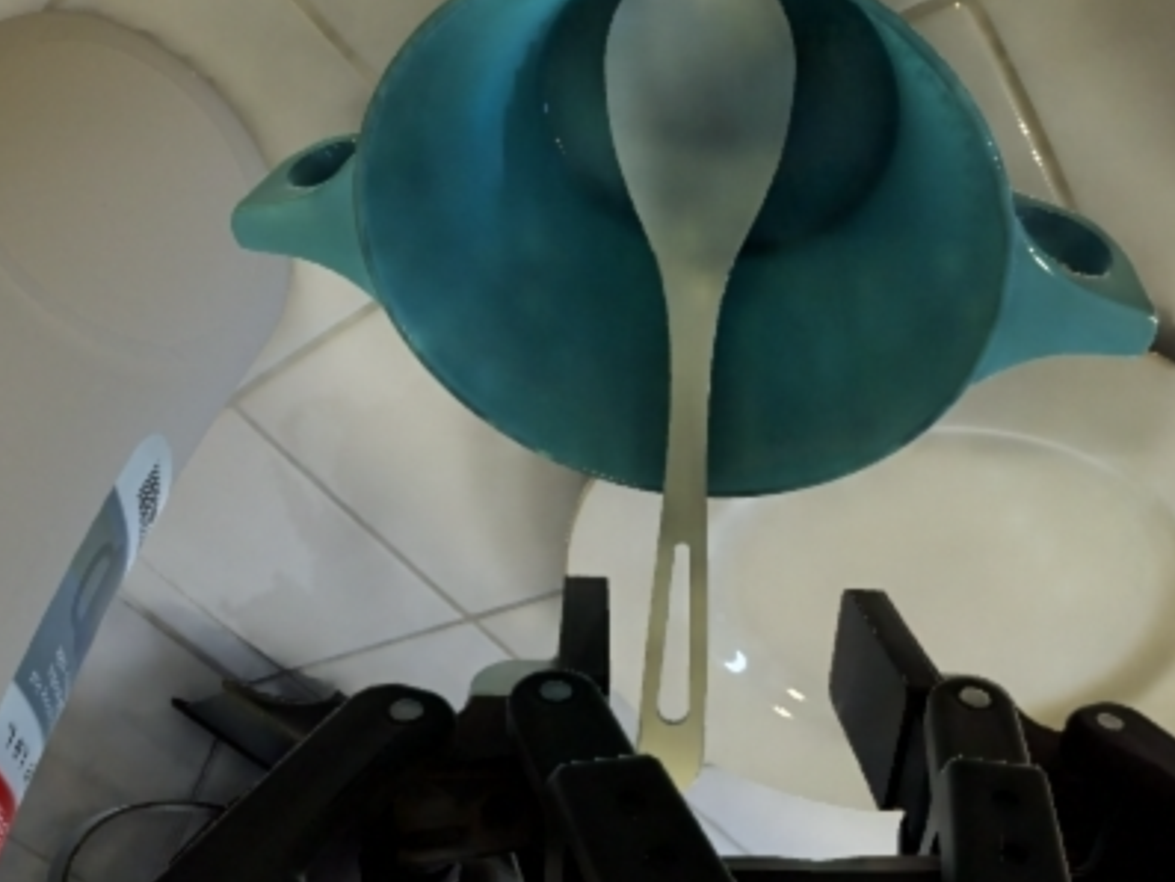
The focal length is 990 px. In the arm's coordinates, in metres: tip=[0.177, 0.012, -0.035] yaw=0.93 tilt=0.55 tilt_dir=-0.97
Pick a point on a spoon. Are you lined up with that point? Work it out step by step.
Spoon: at (720, 99)
Going straight down, the gripper lands at: (753, 404)
Gap right in the picture ≈ -0.016 m
Gap up in the picture ≈ 0.067 m
Picture right, in the arm's axes = (cos(yaw), sin(yaw)) = (cos(0.93), sin(0.93)) = (0.598, 0.802)
Picture up, in the arm's axes = (-sin(yaw), cos(yaw)) = (-0.802, 0.598)
Move = gap right × picture right + gap up × picture up = -0.016 × (0.598, 0.802) + 0.067 × (-0.802, 0.598) = (-0.063, 0.027) m
New position = tip + move = (0.177, 0.012) + (-0.063, 0.027) = (0.114, 0.039) m
Distance to move = √((-0.063)² + 0.027²) = 0.069 m
Lined up (within 0.02 m)? 0.069 ≥ 0.02, so no
